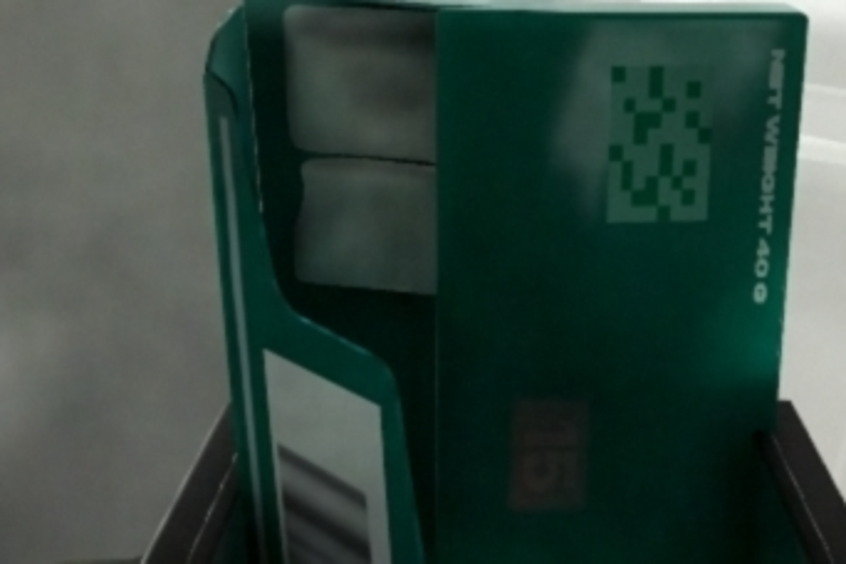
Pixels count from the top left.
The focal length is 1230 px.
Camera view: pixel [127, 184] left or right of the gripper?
left
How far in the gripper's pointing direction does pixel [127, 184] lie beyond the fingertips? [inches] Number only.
3.8
